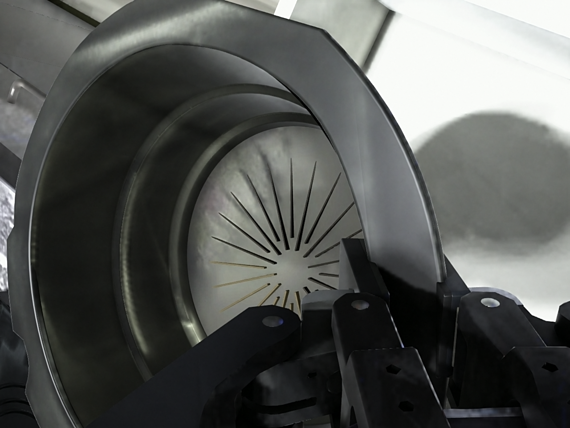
Can you tell how far the surface at (370,154) is from the camera (inches)? Round it.
Answer:
6
depth from camera for the surface at (91,327)
(in inches) Round it.
Answer:
10
What's the distance from my viewpoint to the surface at (531,205) (inches)? Round it.
Answer:
16
